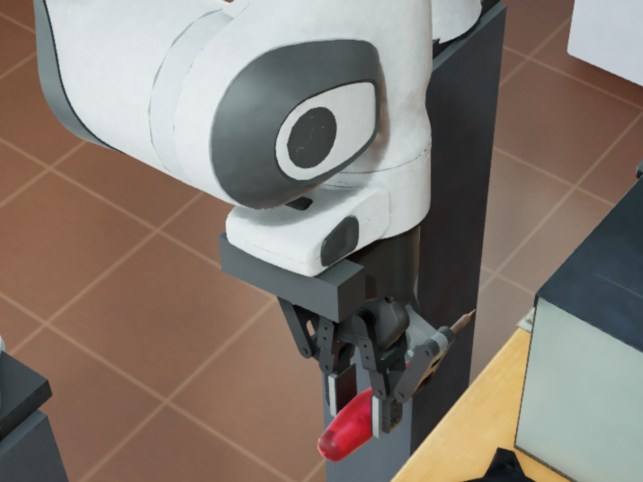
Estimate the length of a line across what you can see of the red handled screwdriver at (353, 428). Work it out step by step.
True size ≈ 2.8 cm
Edges: (338, 413), (367, 442)
Size in the image = √((367 - 338)² + (442 - 413)²) = 41 px
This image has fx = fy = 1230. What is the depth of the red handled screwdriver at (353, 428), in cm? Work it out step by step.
Depth = focal length · true size / size in the image = 1230 · 2.8 / 41 = 84.0 cm
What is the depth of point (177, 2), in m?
0.63
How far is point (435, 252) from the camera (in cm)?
134.2
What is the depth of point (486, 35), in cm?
119.6
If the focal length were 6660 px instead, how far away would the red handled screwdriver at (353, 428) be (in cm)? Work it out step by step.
Depth = focal length · true size / size in the image = 6660 · 2.8 / 41 = 454.8 cm
